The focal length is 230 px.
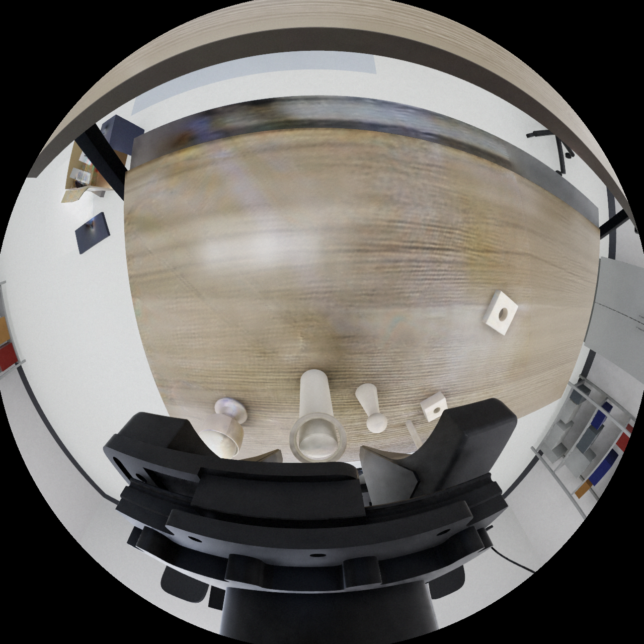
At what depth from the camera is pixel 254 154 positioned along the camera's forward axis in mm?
158

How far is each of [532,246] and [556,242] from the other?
75mm

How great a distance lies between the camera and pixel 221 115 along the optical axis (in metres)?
0.14

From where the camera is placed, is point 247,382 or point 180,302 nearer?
point 180,302

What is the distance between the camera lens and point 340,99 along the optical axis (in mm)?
142

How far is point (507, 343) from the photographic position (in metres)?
0.24

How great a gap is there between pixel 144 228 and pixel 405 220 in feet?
0.85

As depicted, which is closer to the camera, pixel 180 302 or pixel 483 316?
pixel 180 302

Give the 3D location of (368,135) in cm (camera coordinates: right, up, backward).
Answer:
(4.2, 17.0, -15.5)

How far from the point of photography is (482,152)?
0.16 metres

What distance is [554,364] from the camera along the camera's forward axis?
0.867 feet

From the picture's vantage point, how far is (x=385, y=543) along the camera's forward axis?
0.02 m

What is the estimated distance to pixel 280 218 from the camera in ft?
0.59

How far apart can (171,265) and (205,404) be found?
16.7cm

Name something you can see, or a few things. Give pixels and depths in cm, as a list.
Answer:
- wooden egg cup (222, 423): 19.5 cm
- wooden ring (336, 458): 13.3 cm
- larger wooden block (497, 298): 20.4 cm
- small wooden block (435, 404): 24.0 cm

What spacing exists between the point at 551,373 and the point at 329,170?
1.670 feet

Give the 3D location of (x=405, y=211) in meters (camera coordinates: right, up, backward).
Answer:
(0.076, 0.101, -0.181)

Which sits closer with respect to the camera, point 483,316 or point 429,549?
point 429,549
